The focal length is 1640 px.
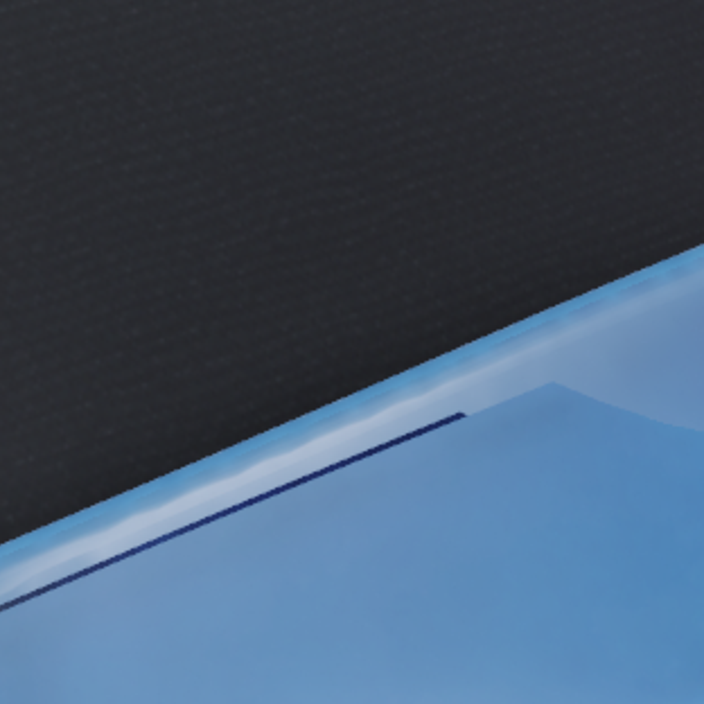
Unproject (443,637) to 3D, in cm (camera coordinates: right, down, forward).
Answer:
(0.6, 2.0, 11.4)

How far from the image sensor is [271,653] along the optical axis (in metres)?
0.12

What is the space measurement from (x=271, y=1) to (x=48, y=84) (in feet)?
0.08

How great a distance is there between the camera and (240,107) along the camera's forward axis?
159 mm

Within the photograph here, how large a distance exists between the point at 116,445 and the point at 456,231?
0.126 ft

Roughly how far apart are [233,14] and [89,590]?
2.60 inches

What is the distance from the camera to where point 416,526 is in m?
0.11

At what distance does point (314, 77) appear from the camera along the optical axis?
16.0 centimetres

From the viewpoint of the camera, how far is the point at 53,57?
15.6 cm

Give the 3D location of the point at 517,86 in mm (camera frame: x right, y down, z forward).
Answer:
(17, -27, 164)

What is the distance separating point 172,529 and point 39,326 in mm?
41

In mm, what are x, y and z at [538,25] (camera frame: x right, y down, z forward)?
(19, -33, 165)

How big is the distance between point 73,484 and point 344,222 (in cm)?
3.5

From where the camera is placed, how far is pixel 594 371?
11.3 centimetres

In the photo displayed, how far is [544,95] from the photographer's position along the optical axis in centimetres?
16.4

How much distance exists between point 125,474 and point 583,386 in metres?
0.05

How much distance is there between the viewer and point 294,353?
155 mm

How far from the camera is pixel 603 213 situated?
163 millimetres
